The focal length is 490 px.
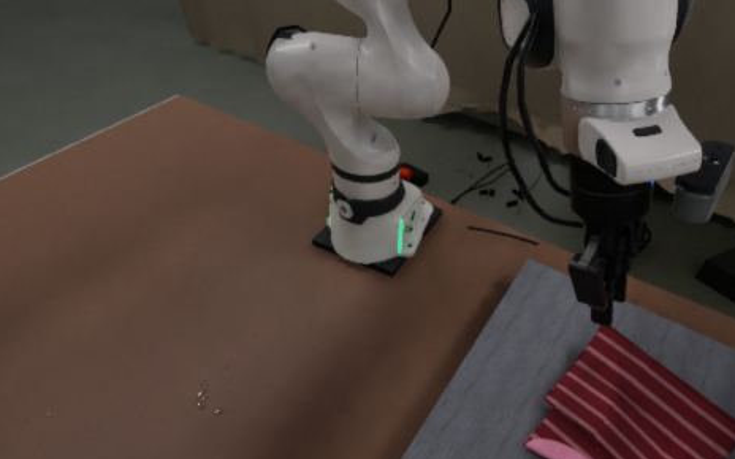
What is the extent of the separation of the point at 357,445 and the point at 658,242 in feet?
5.855

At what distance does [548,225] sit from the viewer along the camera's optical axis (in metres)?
2.036

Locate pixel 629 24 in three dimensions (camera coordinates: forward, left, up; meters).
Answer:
(0.294, -0.178, 0.140)

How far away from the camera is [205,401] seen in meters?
0.808

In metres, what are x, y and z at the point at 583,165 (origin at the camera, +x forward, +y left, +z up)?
(0.373, -0.182, 0.054)

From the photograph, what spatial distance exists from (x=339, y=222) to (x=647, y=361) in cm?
57.6

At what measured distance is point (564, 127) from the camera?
1.224ft

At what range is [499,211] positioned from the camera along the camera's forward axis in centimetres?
212.1

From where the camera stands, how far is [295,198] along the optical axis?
3.687 ft

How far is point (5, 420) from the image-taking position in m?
0.824

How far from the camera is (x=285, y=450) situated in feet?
2.420

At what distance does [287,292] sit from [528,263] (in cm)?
42.6

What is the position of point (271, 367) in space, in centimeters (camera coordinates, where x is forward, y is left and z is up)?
(83.5, 12.1, -21.4)

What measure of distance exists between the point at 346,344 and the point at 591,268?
543 millimetres

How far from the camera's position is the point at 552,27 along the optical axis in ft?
1.159

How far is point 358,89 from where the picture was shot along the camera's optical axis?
73.1 centimetres

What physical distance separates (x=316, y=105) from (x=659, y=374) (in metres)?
0.625
